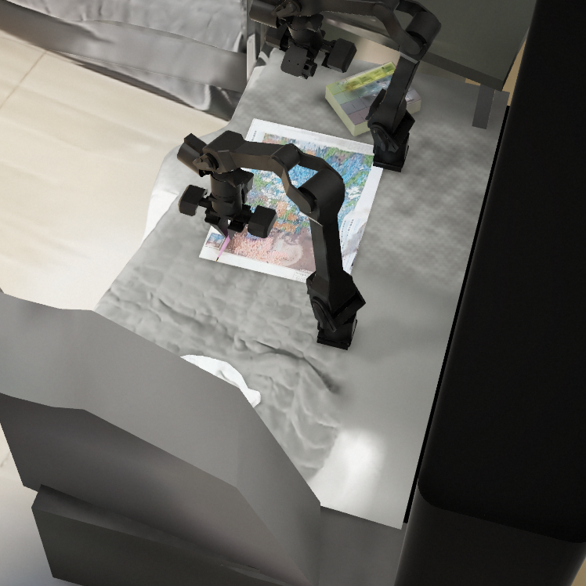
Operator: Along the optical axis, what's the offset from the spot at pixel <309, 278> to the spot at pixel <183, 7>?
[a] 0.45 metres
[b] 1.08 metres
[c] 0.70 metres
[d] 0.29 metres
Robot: c
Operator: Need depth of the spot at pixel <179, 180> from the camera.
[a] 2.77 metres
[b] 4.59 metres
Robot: a
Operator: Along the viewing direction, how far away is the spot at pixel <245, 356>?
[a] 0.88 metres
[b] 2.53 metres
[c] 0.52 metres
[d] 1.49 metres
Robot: b
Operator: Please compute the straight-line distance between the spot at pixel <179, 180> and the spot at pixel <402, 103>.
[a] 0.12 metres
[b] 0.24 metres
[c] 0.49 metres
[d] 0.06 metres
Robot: c
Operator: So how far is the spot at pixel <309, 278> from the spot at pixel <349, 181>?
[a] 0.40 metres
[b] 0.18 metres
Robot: a
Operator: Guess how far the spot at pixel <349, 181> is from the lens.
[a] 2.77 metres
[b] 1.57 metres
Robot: a
